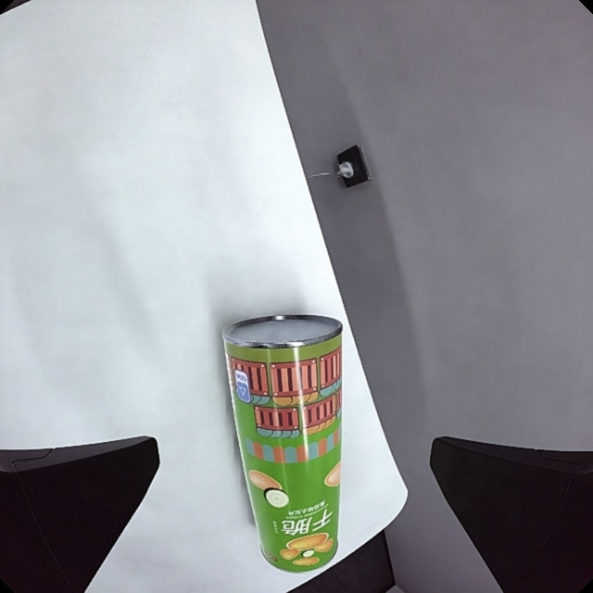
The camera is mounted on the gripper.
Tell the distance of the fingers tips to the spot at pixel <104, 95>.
0.229 m

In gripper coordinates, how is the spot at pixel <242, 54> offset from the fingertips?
left 0.042 m, up 0.247 m, forward 0.069 m

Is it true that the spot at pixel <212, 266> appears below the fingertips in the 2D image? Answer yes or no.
no

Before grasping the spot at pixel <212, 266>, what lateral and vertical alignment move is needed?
left 0.052 m, up 0.077 m

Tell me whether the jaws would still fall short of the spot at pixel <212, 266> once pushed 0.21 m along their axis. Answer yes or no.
no

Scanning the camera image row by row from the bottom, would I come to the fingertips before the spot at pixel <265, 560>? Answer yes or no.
no

